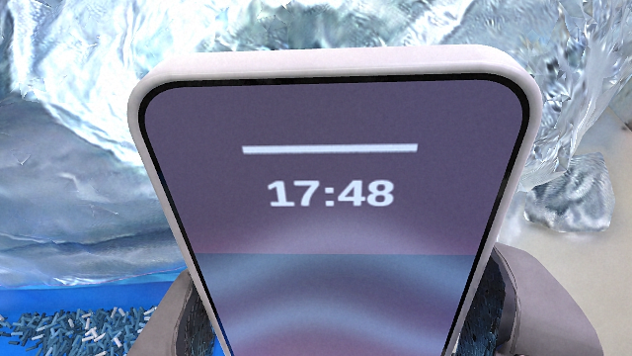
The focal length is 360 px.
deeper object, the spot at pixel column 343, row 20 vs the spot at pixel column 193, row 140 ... spot at pixel column 343, row 20
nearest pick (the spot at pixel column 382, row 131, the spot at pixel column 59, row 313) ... spot at pixel column 382, row 131
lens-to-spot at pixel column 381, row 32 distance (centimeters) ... 15.1
